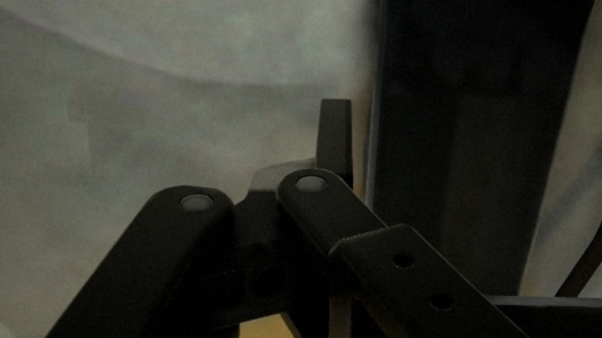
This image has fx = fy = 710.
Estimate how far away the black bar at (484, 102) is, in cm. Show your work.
True size ≈ 4.6 cm
Opposite edges: (375, 75), (563, 123)
Size in pixels = √((563 − 375)² + (123 − 75)²) = 194 px
Depth = focal length × true size ÷ size in pixels = 710 × 4.6 ÷ 194 = 16.8 cm
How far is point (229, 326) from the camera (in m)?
0.119
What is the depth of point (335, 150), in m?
0.134
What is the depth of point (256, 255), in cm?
11.3
